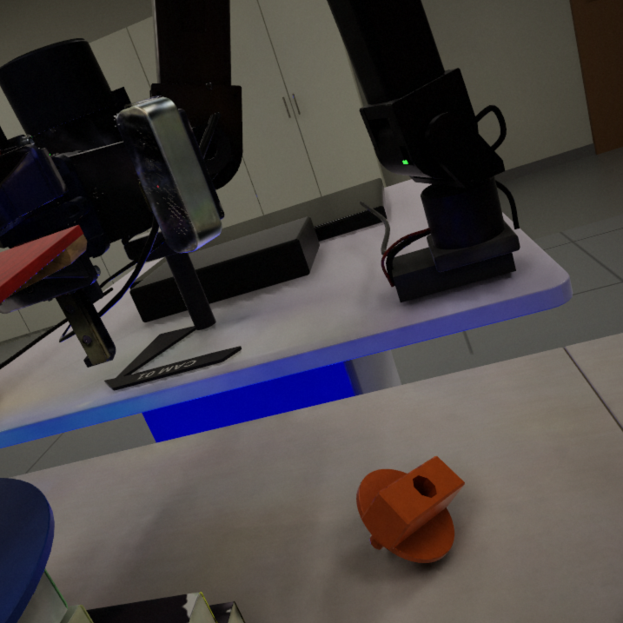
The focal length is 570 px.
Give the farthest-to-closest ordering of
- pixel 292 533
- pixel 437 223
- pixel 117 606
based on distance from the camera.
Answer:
pixel 437 223 > pixel 292 533 > pixel 117 606

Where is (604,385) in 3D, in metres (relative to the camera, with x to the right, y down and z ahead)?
(0.148, 0.037, 0.289)

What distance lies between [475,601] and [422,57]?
0.355 metres

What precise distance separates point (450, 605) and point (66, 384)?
505mm

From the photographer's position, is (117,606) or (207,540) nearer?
(117,606)

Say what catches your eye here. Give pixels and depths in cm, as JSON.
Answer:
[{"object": "red rectangular panel", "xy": [19, 268], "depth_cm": 18.1}, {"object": "orange knob", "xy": [382, 503], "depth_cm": 20.8}]

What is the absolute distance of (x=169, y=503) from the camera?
32.0 cm

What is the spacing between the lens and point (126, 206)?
31.4 cm

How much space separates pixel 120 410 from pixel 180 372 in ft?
0.204

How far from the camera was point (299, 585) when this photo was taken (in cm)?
23.2

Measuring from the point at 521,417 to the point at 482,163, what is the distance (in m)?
0.221

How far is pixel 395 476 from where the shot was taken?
241 millimetres

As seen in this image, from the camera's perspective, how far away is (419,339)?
453mm

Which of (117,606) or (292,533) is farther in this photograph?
(292,533)

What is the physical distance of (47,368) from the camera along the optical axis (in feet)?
2.246

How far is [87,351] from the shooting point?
0.327m

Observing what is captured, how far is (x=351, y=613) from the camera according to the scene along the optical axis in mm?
211

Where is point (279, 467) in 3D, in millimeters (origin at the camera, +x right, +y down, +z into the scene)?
(-18, 87, 317)
